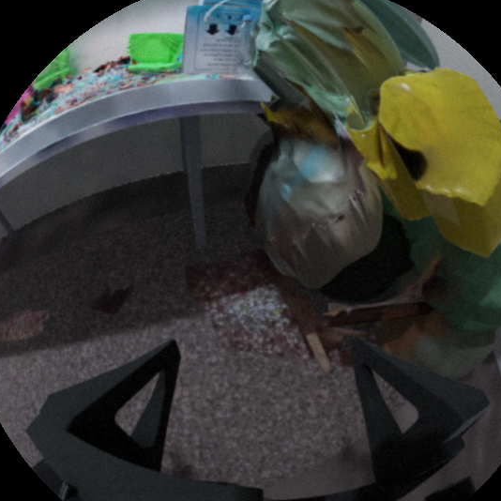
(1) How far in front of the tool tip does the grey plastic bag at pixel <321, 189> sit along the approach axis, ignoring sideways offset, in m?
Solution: 0.320 m.
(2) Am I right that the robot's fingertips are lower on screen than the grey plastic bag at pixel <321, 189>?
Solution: Yep.
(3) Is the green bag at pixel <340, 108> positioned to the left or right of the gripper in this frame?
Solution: Right.
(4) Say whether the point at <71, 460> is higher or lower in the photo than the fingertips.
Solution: Lower.
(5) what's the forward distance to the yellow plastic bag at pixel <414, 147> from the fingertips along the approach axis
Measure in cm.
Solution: 16.7 cm.
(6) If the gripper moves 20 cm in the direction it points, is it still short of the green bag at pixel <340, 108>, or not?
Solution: Yep.
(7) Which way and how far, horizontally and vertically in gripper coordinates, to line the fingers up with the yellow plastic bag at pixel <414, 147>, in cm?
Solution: 20.3 cm to the right; 15.9 cm up.
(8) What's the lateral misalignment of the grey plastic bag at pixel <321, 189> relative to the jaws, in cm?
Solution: 11.0 cm to the right.
